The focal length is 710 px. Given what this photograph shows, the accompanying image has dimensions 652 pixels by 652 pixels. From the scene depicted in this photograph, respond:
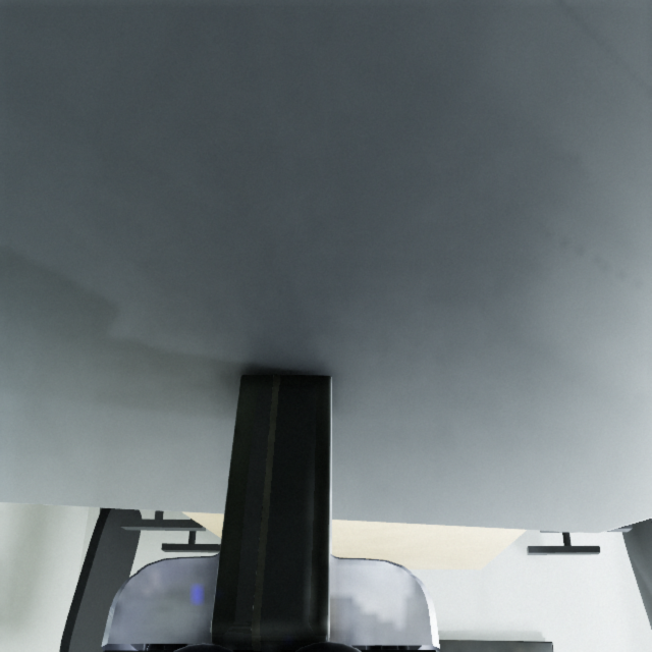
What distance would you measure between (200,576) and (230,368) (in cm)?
2.8

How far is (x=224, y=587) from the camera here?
76 millimetres

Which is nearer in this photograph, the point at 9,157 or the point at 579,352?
the point at 9,157

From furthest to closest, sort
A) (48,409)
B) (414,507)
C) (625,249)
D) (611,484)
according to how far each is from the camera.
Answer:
(414,507) → (611,484) → (48,409) → (625,249)

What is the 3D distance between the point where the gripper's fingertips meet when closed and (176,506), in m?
0.099

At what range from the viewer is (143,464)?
148 millimetres

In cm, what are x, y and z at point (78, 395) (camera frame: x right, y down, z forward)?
(-3.8, 1.1, 10.8)

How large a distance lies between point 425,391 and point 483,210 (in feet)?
0.153

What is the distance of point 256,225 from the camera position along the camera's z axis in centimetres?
6.4

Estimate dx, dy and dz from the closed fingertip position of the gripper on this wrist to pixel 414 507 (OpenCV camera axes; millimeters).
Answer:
(29, 34, 78)

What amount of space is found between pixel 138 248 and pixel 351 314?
0.025 meters

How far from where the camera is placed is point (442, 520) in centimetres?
20.0

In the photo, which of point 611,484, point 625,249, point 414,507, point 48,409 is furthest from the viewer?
point 414,507

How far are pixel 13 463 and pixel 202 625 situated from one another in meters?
0.091

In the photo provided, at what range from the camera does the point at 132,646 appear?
3.26 inches

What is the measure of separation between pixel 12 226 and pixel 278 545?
0.043m

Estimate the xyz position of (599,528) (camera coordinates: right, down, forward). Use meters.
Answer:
(0.080, 0.059, 0.206)

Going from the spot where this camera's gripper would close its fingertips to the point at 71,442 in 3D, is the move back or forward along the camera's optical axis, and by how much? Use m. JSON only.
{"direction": "forward", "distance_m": 0.027}

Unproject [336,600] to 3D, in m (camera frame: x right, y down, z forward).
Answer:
(0.001, 0.030, 0.077)

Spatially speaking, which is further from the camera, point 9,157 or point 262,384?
point 262,384

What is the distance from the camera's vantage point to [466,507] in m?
0.183

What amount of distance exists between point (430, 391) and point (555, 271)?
0.037 m

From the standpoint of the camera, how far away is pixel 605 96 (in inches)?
1.90

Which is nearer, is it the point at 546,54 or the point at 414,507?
the point at 546,54

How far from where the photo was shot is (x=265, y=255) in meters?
0.069

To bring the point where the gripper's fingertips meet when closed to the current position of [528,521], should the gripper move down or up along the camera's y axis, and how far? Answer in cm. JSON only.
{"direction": "down", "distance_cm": 4.2}

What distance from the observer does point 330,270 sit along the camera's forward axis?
7.1cm
